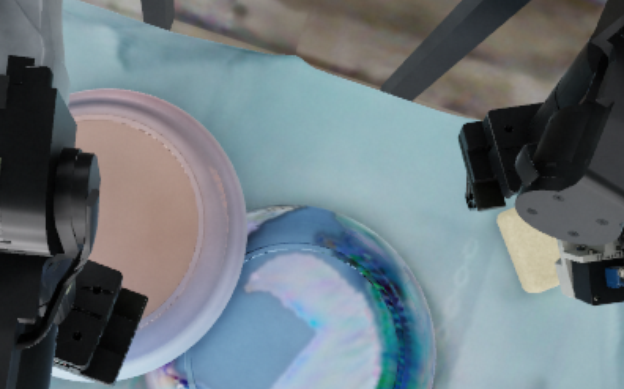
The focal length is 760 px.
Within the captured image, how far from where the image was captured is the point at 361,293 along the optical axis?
2.099 feet

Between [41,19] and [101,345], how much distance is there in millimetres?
234

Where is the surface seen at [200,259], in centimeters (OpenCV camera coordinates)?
(-8.8, 5.1, 59.1)

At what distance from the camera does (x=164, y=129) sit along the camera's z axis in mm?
612

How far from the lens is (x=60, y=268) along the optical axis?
365mm

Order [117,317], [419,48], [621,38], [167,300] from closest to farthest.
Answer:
[621,38] → [117,317] → [167,300] → [419,48]

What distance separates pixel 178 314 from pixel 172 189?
100 millimetres

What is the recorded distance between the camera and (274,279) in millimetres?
629

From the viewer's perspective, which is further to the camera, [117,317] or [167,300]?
[167,300]

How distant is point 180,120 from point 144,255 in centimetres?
11.8

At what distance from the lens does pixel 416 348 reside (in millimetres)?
644

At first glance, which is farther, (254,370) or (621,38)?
(254,370)

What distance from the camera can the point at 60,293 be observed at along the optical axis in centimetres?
32.3

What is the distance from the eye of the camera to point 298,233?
25.14 inches

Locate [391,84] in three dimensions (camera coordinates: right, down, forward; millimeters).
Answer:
(138, -195, 1394)

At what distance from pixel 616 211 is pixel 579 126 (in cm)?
5.3

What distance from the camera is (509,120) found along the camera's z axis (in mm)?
558
